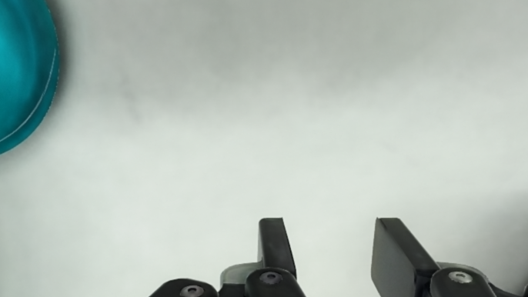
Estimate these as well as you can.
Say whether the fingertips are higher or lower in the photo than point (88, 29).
Lower
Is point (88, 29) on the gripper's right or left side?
Left
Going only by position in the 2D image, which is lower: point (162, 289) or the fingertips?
Point (162, 289)
